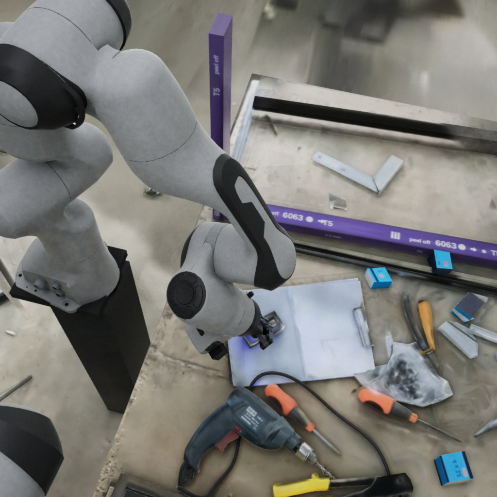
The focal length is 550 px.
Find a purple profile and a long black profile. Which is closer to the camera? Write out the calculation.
Purple profile: pixel (404, 243), depth: about 128.2 cm
Long black profile: pixel (453, 138), depth: about 147.3 cm
Compare the depths: 128.2 < 147.3
Answer: purple profile
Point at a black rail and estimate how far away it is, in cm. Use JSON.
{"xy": [472, 280], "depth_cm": 126.1}
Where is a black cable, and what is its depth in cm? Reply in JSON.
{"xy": [272, 372], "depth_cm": 109.5}
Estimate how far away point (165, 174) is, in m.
0.703
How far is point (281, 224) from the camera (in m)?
1.306
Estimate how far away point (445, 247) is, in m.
1.280
